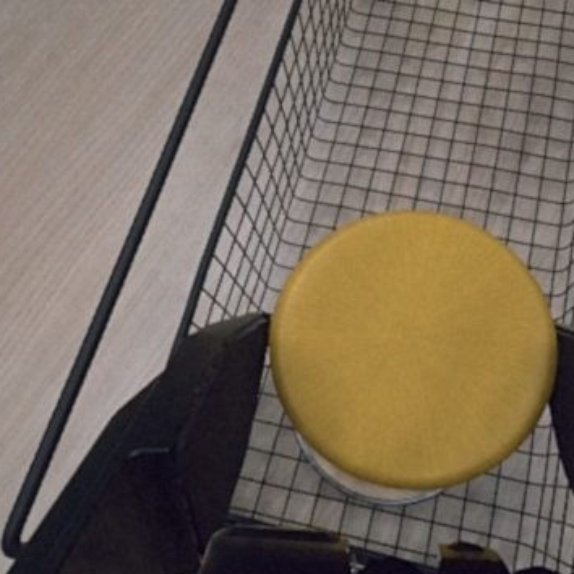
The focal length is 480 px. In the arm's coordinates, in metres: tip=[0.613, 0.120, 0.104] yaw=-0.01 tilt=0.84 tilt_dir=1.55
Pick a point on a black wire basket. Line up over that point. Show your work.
Black wire basket: at (276, 62)
Going straight down, the gripper lands at: (387, 394)
Error right in the image ≈ -0.051 m
Error up in the image ≈ 0.118 m
Image right, in the arm's axes = (cos(yaw), sin(yaw)) = (cos(-0.01), sin(-0.01)) = (1.000, -0.010)
Image up, in the arm's axes = (-sin(yaw), cos(yaw)) = (0.010, 1.000)
Move = error right × image right + error up × image up = -0.051 × (1.000, -0.010) + 0.118 × (0.010, 1.000) = (-0.050, 0.119) m
New position = tip + move = (0.613, 0.120) + (-0.050, 0.119) = (0.563, 0.239) m
Length of the move = √((-0.050)² + 0.119²) = 0.129 m
Lined up before moving (within 0.02 m)? 0.129 ≥ 0.02, so no
